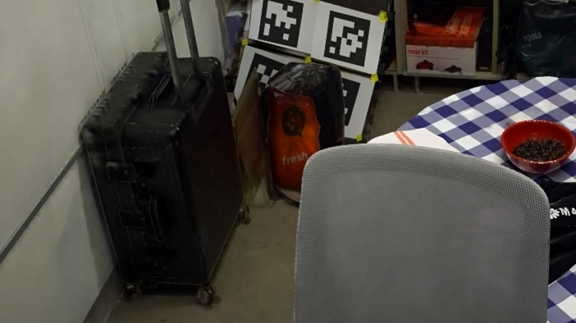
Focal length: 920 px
Question: How wide does the red bowl at (514, 134) measure?
Answer: Approx. 0.16 m.

Question: Depth reading at the red bowl at (514, 134)?
Answer: Approx. 2.10 m.

Question: Between the black suitcase and the gray office chair at (441, 288), which is nearer the lens?
Answer: The gray office chair.

